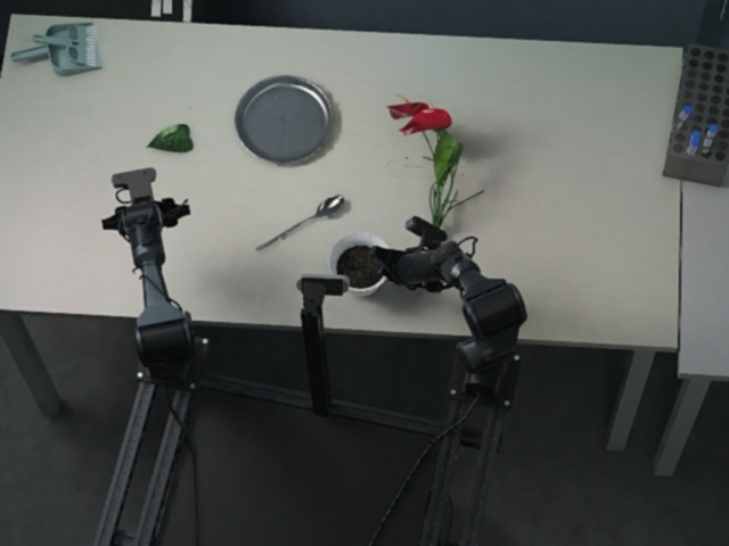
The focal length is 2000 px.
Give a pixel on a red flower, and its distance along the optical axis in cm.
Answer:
[447,154], 392.1 cm

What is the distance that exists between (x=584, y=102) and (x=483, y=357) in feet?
2.304

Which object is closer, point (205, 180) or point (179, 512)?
point (179, 512)

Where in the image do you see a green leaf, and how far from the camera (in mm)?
[168, 142], 4032 mm

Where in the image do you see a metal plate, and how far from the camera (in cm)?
(281, 127), 405.2 cm

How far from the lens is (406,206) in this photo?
13.059 ft

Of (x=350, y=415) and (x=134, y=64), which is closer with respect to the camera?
(x=350, y=415)

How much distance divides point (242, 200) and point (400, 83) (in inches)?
16.18

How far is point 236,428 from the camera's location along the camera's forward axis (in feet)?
12.547

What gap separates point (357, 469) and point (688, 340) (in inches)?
27.00

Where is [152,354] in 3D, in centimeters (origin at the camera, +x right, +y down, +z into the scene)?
(-36.2, 13.9, 341.7)

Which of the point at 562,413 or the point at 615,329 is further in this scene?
the point at 562,413

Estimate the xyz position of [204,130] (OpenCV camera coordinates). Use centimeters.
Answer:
(-32.4, -28.9, 405.5)

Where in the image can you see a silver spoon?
[330,208]

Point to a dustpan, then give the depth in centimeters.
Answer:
[57, 64], 411.9 centimeters

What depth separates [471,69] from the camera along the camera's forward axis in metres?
4.097

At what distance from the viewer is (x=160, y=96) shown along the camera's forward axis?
4088mm

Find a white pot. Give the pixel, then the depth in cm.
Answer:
(366, 238), 387.2 cm

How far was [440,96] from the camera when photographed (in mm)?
4075

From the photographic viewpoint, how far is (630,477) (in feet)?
14.869

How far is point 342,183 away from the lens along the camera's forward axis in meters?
4.003

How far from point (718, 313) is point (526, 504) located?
0.837 metres

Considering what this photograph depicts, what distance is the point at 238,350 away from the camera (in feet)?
15.321
